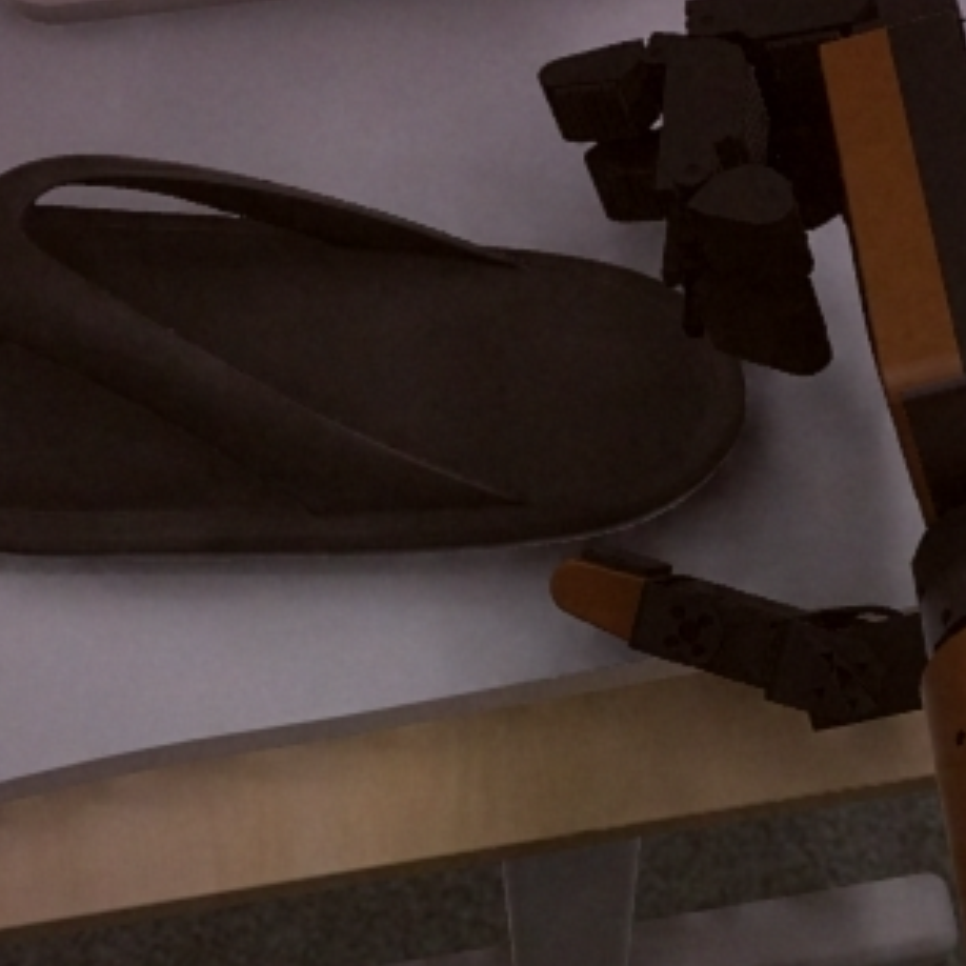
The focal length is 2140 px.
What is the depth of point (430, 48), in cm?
72.1
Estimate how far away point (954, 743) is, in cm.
43.8
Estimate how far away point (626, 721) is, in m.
0.645
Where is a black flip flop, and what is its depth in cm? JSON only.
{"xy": [440, 424], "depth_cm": 63.4}
